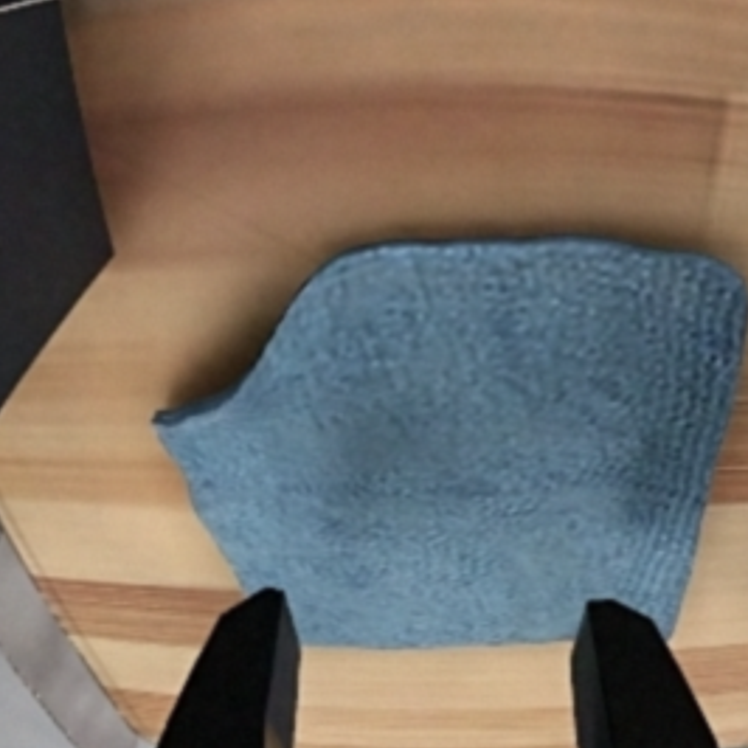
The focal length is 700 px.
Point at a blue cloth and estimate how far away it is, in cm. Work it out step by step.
Location: (434, 414)
Endpoints: (168, 452), (725, 433)
Size in pixels = √((725 - 168)² + (452 - 433)²) = 557 px
True size ≈ 10.8 cm
Depth = focal length × true size / size in pixels = 700 × 10.8 / 557 = 13.6 cm
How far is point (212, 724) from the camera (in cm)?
9.4
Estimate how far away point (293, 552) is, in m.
0.151
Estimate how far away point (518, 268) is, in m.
0.109
